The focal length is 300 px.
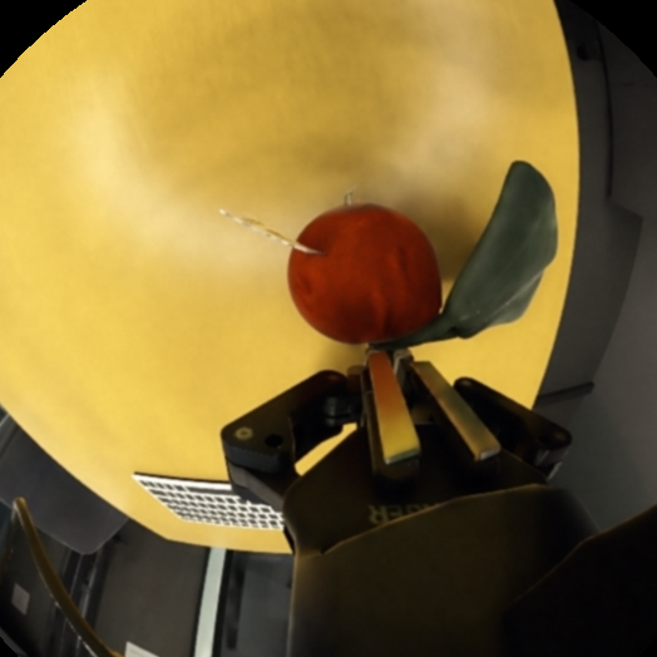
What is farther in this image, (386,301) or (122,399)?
(122,399)

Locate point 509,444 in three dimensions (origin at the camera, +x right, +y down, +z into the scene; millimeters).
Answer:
(79, 48, 104)

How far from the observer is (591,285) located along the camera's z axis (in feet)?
3.99

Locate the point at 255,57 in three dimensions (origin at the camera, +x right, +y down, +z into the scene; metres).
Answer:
(-0.041, -0.157, 0.117)

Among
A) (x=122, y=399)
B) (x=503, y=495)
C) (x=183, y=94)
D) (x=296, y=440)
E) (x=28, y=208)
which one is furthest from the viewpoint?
(x=122, y=399)

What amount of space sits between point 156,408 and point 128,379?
4.8cm

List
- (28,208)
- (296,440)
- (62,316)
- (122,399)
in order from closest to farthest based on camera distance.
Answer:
(296,440)
(28,208)
(62,316)
(122,399)

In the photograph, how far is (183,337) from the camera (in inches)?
9.09

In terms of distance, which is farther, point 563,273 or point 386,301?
point 563,273

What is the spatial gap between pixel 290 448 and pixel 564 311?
1859 mm

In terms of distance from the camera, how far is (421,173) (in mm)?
157

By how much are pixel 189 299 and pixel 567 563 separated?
9.35 inches

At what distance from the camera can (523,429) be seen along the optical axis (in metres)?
0.09

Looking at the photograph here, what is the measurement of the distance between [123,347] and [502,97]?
14.18 inches

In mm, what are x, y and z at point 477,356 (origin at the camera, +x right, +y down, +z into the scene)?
(128, 22, 234)

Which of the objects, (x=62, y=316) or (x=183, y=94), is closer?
(x=183, y=94)

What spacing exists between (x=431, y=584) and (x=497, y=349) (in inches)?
9.56

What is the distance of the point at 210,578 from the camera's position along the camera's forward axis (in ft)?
3.90

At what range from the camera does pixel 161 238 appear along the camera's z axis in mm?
182

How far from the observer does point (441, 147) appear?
14.6 cm

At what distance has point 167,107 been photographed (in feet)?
0.43

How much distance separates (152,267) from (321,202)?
0.436 feet

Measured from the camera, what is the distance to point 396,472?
0.07 meters
